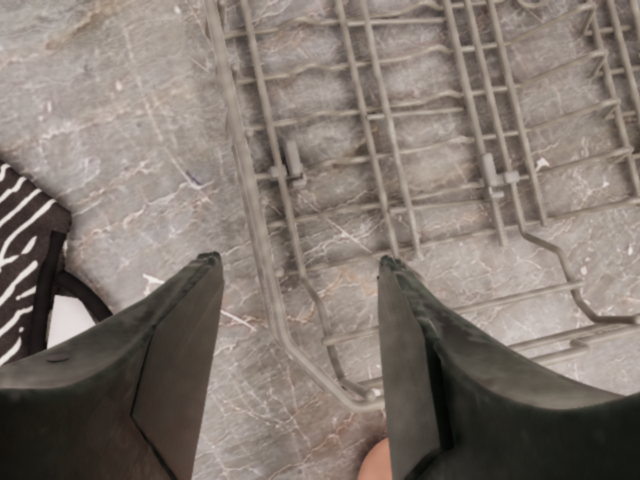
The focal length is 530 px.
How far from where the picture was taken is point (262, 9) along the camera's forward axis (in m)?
0.325

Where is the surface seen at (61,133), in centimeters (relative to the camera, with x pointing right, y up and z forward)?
(-14.7, 6.0, 29.4)

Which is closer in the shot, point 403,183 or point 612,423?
point 612,423

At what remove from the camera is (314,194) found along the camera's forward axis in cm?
31.9

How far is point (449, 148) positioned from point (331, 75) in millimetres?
88

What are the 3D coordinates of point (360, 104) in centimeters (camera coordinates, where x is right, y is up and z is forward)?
(2.4, 8.2, 31.9)

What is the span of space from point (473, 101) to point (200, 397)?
270 mm

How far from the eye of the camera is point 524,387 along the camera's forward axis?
70 millimetres

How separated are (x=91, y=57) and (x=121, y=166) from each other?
0.067 metres

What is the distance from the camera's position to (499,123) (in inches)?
13.21

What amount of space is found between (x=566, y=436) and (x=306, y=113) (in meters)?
0.293

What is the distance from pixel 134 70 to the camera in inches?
12.04

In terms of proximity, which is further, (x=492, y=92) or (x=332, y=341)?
(x=492, y=92)

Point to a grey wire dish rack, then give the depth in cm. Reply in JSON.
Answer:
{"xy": [579, 346], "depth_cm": 23.5}

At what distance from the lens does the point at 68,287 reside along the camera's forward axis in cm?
27.0

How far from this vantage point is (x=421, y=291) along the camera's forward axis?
11.9 centimetres

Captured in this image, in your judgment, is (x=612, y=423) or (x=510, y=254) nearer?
(x=612, y=423)

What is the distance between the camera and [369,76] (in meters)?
0.334
